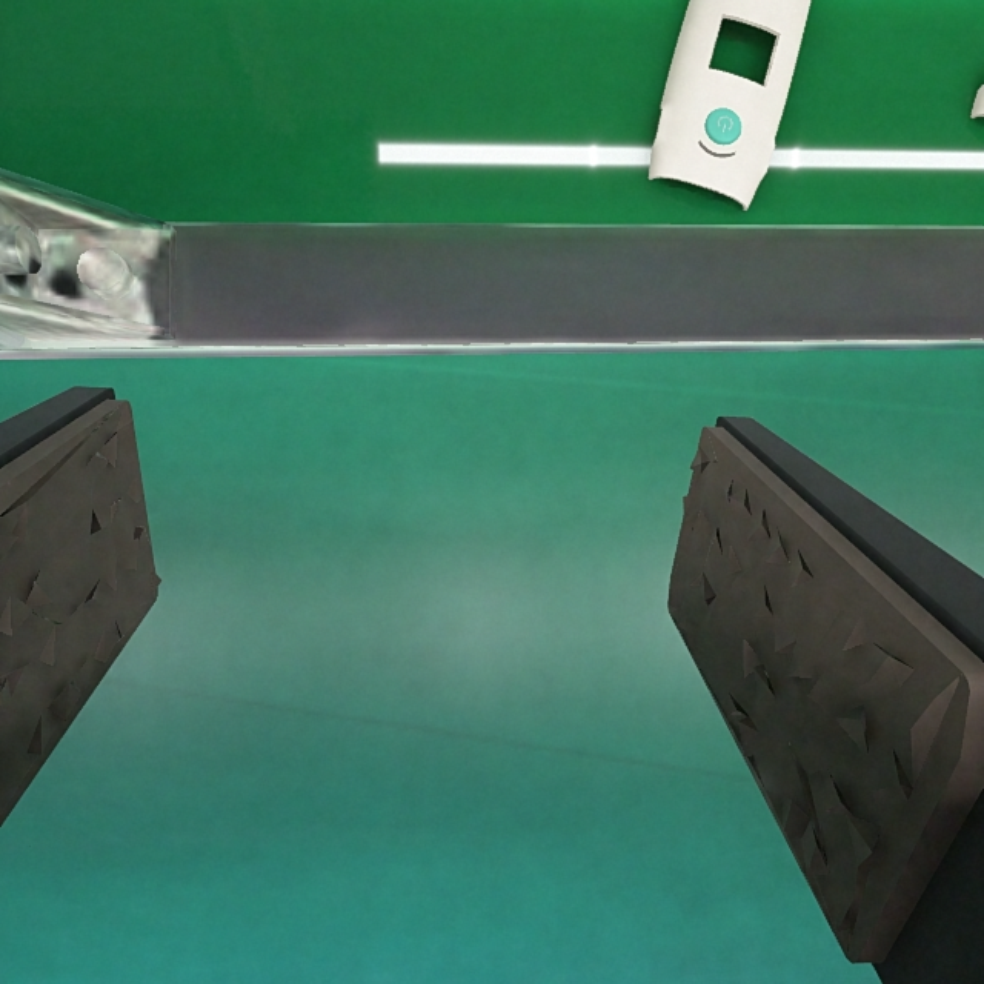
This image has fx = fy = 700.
### Say whether the white thermometer shell at x=715, y=131 is left of the gripper. (Y/N)
N

### Say whether pixel x=638, y=77 is left of the gripper. (Y/N)
N

### Say whether pixel x=3, y=68 is left of the gripper. (Y/N)
Y

### Give me the fingertip distance to pixel x=443, y=177. Tell me briefly.
From the end effector fingertips to pixel x=443, y=177 it is 0.180 meters.

### If we only count the gripper's forward direction, how far is pixel x=3, y=68 from the fingertips? Tell me briefly.
Along the gripper's pointing direction, pixel x=3, y=68 lies ahead of the fingertips by 0.189 meters.

